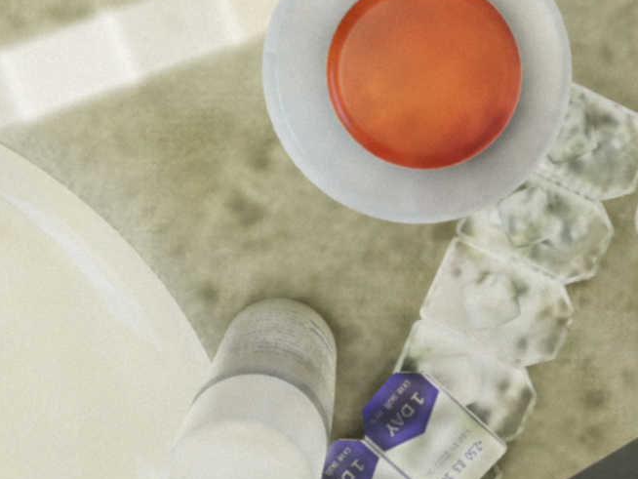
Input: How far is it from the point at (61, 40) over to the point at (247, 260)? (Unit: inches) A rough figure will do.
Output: about 3 in
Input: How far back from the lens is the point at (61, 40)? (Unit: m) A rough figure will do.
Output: about 0.35 m
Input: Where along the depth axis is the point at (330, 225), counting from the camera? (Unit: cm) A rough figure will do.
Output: about 36 cm
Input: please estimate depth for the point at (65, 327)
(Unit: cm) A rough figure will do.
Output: about 51 cm
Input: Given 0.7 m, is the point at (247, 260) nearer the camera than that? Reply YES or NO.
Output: YES
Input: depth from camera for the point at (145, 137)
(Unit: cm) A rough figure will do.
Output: about 35 cm
